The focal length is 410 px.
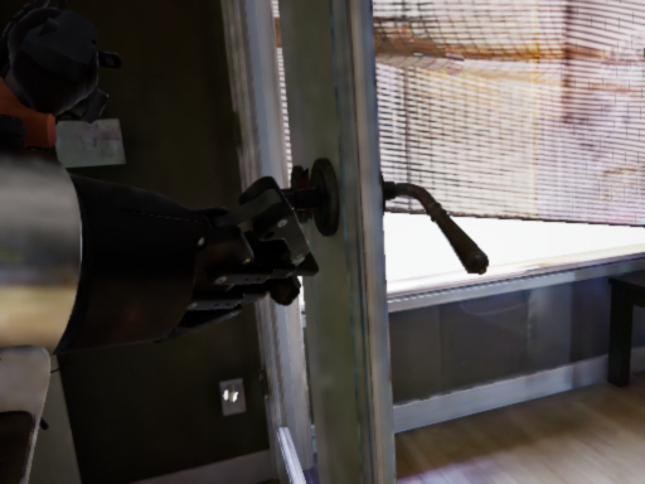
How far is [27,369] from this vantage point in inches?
5.16

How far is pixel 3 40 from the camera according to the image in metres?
0.184

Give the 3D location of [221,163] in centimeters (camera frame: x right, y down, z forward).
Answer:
(-28.7, -22.3, 116.2)

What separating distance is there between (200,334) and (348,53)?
1.076m

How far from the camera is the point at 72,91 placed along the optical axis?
0.171 meters

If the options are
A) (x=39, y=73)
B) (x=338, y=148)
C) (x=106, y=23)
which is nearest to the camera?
(x=39, y=73)

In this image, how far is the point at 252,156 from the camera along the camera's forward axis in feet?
3.369

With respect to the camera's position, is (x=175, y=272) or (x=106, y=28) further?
(x=106, y=28)

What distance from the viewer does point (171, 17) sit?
1.077m

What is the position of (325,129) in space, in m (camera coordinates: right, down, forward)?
(0.003, -0.093, 0.338)

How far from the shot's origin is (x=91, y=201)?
6.06 inches

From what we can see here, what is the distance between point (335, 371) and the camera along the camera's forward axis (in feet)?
1.306

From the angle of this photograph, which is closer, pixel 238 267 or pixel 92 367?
pixel 238 267

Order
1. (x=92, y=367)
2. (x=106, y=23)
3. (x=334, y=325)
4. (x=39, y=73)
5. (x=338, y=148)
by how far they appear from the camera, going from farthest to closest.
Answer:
(x=92, y=367), (x=106, y=23), (x=334, y=325), (x=338, y=148), (x=39, y=73)

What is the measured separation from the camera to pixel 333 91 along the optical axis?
30.9cm

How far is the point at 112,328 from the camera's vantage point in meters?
0.161

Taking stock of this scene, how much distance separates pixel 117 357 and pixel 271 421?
0.490 m

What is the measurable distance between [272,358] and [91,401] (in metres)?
0.537

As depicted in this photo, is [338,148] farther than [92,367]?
No

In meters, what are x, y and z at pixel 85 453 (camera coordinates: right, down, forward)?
(-0.680, 0.604, 1.176)

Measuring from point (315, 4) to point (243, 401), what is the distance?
119.5 centimetres

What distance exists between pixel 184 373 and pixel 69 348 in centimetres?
116.1

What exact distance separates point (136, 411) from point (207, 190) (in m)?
0.675
